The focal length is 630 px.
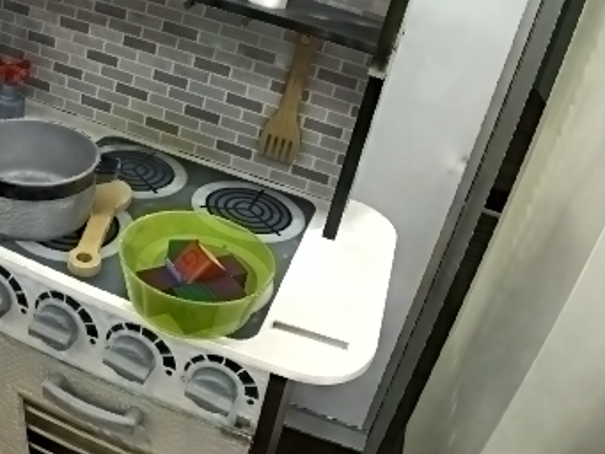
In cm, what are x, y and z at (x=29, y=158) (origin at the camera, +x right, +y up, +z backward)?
(-26.6, 6.0, -56.7)

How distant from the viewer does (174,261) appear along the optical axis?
1.541 ft

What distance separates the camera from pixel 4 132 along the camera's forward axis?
538 millimetres

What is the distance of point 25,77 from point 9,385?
327mm

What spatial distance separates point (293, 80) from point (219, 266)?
252mm

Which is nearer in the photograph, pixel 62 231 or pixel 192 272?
pixel 192 272

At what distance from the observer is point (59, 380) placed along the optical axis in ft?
1.752

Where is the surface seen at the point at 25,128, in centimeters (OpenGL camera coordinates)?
(-26.4, 8.6, -55.1)

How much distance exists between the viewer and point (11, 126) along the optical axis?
1.775 feet

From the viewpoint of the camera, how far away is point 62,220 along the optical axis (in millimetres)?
496

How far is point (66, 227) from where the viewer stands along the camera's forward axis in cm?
50.3

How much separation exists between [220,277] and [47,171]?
23.2 centimetres

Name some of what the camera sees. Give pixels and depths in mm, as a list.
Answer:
- green bowl (158,309): 427 mm
- pot (18,183): 455 mm
- oven door (45,444): 617 mm

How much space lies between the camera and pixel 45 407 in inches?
22.53

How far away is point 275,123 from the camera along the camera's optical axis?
661mm

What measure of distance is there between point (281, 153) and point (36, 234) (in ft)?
0.940
